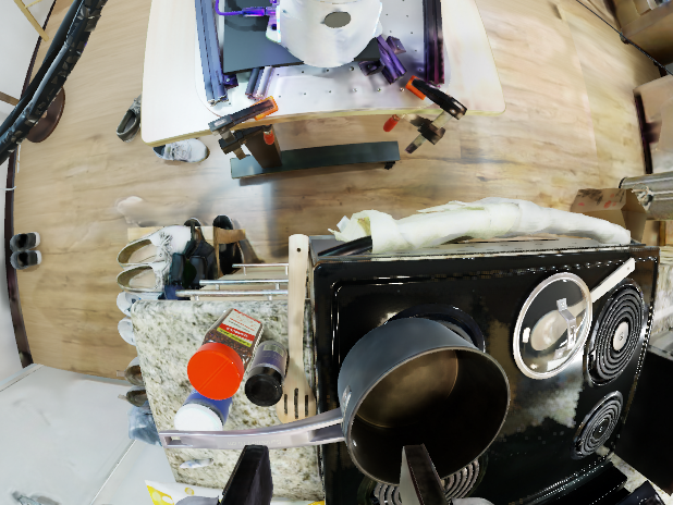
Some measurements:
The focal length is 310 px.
From the viewpoint of this photo, the wooden slotted spatula located at column 294, row 296 is 417 mm away.
The distance from the camera to the clear lid located at column 563, row 300 is 387 mm.
The point at column 579, row 475 appears at a camera distance of 467 mm.
Of the cream towel located at column 469, row 216 and the black pot located at column 376, row 414, the camera is closer to the black pot.
The photo places the stove burner coil located at column 603, row 427 at a depth of 450 mm.
Depth comparison of the point at column 80, row 131 and the whitish cloth located at column 551, row 218: the farther is the point at column 80, row 131.
